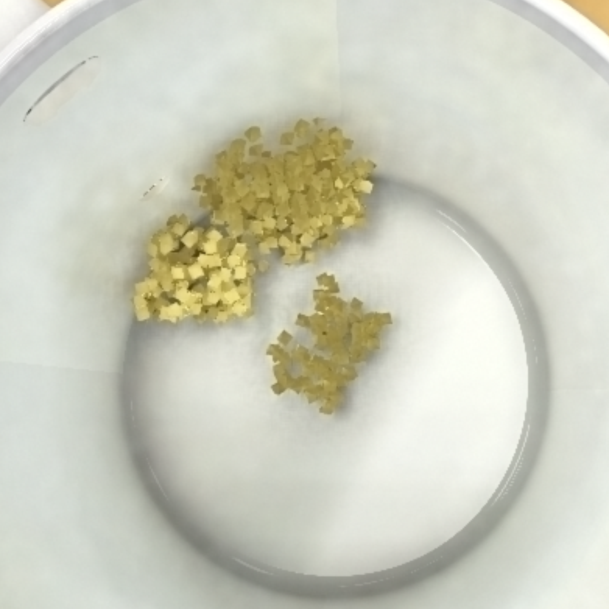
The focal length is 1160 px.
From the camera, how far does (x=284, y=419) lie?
0.169 m

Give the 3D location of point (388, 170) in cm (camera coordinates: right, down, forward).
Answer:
(1.2, -1.9, 16.6)

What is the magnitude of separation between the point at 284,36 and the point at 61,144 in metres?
0.024

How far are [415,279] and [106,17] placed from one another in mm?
80

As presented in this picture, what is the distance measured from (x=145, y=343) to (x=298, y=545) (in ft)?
0.121

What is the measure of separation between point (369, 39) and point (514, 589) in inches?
2.51

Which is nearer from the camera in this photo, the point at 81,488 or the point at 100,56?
the point at 100,56

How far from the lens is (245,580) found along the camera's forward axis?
0.541 feet

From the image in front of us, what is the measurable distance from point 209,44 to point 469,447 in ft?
0.254

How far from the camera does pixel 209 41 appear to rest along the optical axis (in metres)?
0.114

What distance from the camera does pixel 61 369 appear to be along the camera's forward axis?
14.2 centimetres

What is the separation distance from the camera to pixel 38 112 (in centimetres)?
10.6

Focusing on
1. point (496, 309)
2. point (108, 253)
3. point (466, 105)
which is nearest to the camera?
point (466, 105)

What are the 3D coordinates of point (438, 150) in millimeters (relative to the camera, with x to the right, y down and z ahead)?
(17, -20, 148)

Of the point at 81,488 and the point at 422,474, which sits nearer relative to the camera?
the point at 81,488

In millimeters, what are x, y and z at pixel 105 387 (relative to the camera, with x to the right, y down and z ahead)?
(-27, 11, 161)

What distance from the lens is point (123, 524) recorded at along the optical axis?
0.486 feet

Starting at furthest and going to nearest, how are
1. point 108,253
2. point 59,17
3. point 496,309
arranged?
point 496,309, point 108,253, point 59,17

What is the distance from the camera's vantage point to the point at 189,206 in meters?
0.163

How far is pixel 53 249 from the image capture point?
0.426 feet

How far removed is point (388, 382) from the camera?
0.553 ft

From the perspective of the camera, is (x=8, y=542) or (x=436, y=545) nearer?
(x=8, y=542)
